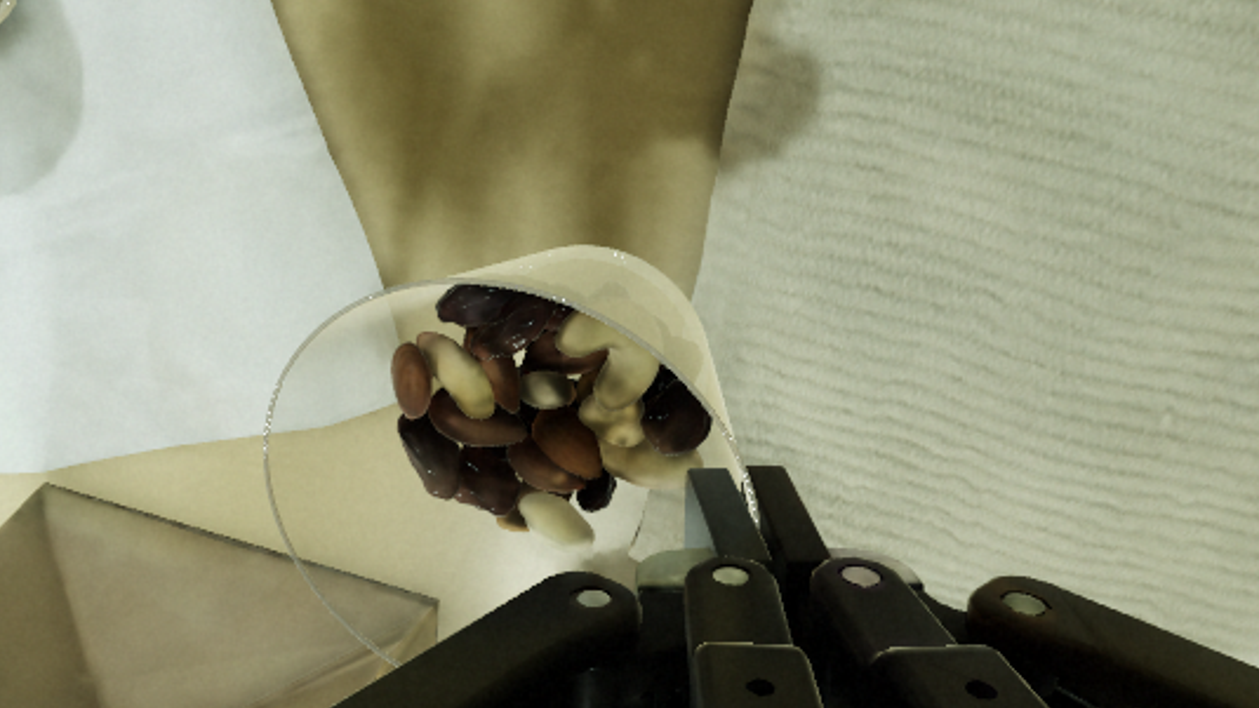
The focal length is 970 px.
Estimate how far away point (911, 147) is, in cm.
24.7
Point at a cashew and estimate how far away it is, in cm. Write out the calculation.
Position in the image: (474, 401)
Opposite edges: (427, 331), (491, 413)
Apparent size = √((491 - 427)² + (413 - 331)²) = 104 px
Real size ≈ 2.1 cm
Distance from the camera = focal length · real size / apparent size = 970 · 2.1 / 104 = 19.6 cm
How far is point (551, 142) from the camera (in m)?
0.28
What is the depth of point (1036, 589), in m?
0.12
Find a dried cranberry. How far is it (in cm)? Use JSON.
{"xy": [507, 339], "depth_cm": 17.8}
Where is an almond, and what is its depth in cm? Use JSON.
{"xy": [412, 382], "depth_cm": 18.6}
